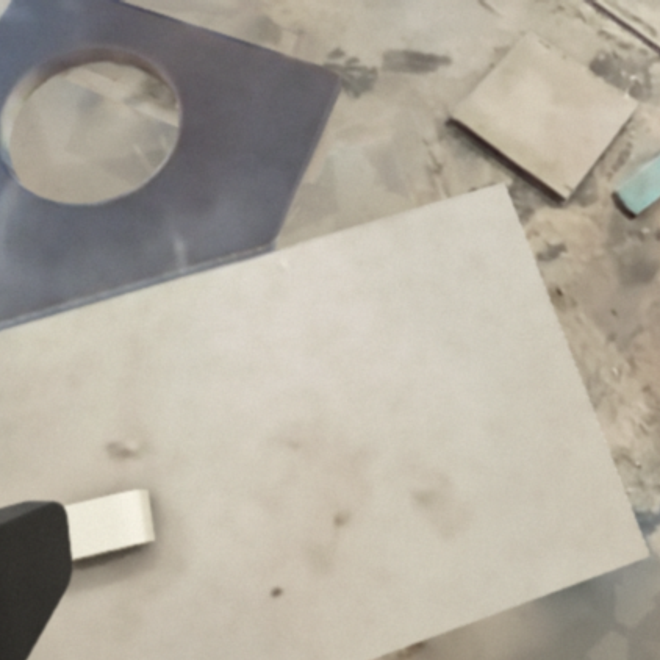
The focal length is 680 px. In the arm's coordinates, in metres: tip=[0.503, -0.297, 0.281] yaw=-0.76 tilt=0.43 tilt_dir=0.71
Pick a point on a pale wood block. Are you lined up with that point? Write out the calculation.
Pale wood block: pixel (108, 518)
Going straight down, the gripper lands at: (407, 520)
Error right in the picture ≈ -0.130 m
Error up in the picture ≈ 0.002 m
Picture right, in the arm's axes = (cos(yaw), sin(yaw)) = (cos(-0.76), sin(-0.76)) = (0.725, -0.689)
Picture up, in the arm's axes = (-sin(yaw), cos(yaw)) = (0.689, 0.725)
Move = error right · picture right + error up · picture up = -0.130 · (0.725, -0.689) + 0.002 · (0.689, 0.725) = (-0.093, 0.091) m
New position = tip + move = (0.503, -0.297) + (-0.093, 0.091) = (0.410, -0.206) m
Length of the move = √((-0.093)² + 0.091²) = 0.130 m
Lined up (within 0.02 m)? 0.130 ≥ 0.02, so no
